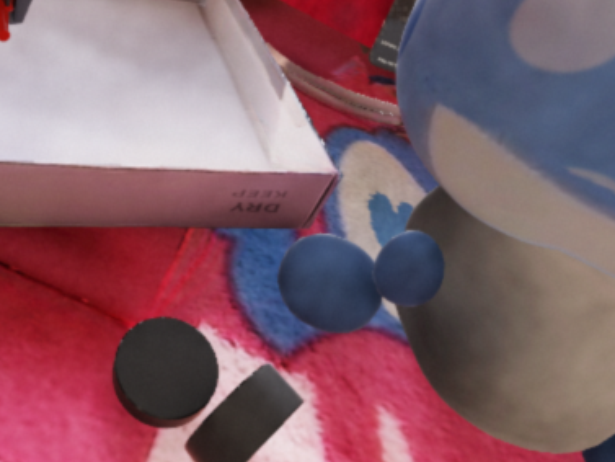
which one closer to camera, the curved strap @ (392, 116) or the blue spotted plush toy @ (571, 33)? The blue spotted plush toy is the nearer one.
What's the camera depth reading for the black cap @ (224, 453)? I'd estimate 11.7 cm.
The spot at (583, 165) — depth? 11.2 cm.
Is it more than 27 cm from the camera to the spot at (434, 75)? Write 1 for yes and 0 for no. 0
